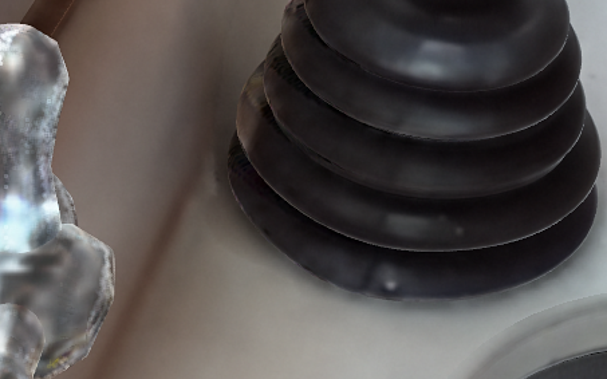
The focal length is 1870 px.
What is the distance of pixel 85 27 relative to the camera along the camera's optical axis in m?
0.454

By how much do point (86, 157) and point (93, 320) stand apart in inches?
10.32

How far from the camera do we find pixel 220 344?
1.592 ft

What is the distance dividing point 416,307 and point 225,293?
0.168 feet

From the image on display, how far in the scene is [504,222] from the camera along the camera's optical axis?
496 millimetres

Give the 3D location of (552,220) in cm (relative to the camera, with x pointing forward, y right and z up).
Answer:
(50.4, 6.7, -0.8)

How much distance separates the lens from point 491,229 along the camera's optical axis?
49.5 cm

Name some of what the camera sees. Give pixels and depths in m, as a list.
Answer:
- tap handle (22, 324): 0.191 m
- black sink plunger (428, 62): 0.480 m

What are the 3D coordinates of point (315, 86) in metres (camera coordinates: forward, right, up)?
(0.492, 0.003, 0.027)

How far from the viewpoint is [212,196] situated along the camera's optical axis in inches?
20.80

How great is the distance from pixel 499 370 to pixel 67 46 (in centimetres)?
14.5

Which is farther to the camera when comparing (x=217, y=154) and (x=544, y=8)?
(x=217, y=154)

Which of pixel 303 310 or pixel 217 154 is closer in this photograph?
pixel 303 310

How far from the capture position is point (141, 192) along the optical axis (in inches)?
19.38

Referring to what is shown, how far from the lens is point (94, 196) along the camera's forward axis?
46.3 cm

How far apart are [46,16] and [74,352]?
269 mm

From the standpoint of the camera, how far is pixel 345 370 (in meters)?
0.482
